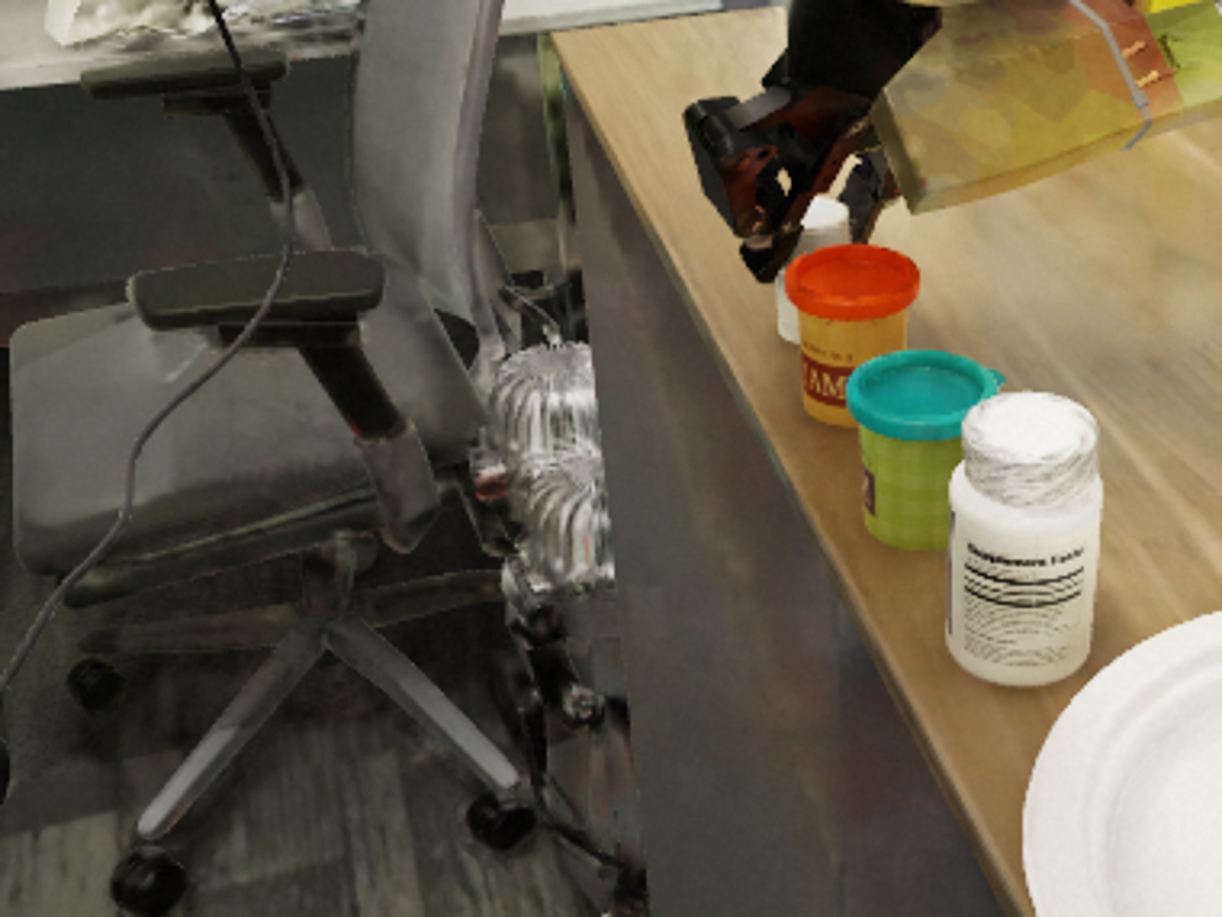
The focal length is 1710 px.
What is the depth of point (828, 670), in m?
1.274
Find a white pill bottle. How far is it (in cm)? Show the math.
Location: (1046, 622)
Opposite edges: (948, 570), (1096, 580)
Size in the image = sqrt((1096 - 948)**2 + (580 - 570)**2) = 148 px
Actual size ~ 4.5 cm
Depth = focal length * actual size / size in the image = 1710 * 4.5 / 148 = 52.0 cm
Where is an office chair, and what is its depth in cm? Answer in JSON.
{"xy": [252, 477], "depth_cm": 162.8}
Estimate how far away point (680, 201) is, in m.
0.847
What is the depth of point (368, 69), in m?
1.954
